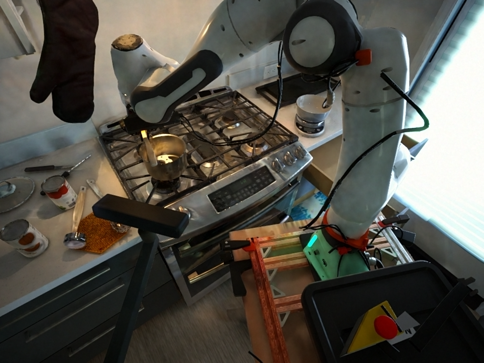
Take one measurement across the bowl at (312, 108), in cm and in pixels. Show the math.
Actual size ≈ 17.9 cm
Edges: (295, 108), (331, 108)
Size in the image = 331 − 295 = 36 px
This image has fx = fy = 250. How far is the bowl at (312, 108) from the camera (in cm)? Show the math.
Depth = focal length × actual size ÷ size in the image = 250 × 17.9 ÷ 36 = 124.3 cm
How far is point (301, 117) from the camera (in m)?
1.28
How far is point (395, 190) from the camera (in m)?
0.54
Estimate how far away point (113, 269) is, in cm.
94.3
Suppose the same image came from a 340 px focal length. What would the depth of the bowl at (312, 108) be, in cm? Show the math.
Depth = focal length × actual size ÷ size in the image = 340 × 17.9 ÷ 36 = 169.1 cm
